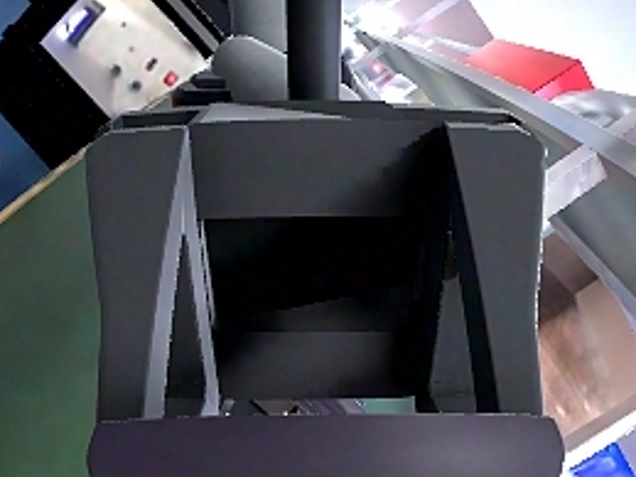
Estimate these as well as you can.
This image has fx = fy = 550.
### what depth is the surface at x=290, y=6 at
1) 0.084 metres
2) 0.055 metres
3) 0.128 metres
3

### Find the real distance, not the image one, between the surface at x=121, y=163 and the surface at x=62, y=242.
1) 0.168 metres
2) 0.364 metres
2

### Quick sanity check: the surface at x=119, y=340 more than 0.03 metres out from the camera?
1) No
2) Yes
2

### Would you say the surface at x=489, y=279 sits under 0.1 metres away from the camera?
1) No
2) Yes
2

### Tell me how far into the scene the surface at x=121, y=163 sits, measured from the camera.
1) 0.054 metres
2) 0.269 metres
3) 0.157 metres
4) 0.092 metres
4

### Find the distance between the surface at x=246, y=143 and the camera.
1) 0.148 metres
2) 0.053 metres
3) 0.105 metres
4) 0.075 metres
3

